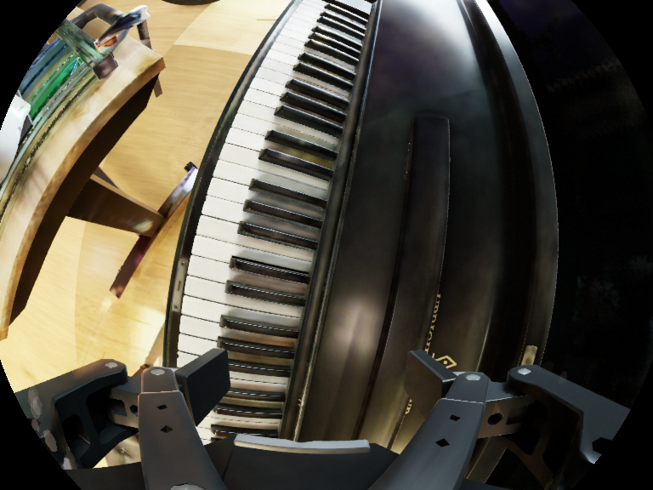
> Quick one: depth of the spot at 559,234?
about 0.139 m
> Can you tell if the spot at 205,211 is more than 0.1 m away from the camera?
yes
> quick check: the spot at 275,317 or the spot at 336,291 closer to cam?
the spot at 336,291
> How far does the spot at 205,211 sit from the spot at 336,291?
about 0.173 m
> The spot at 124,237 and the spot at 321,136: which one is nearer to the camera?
the spot at 321,136
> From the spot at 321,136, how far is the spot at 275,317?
about 0.246 m
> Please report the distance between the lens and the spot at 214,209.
about 0.253 m
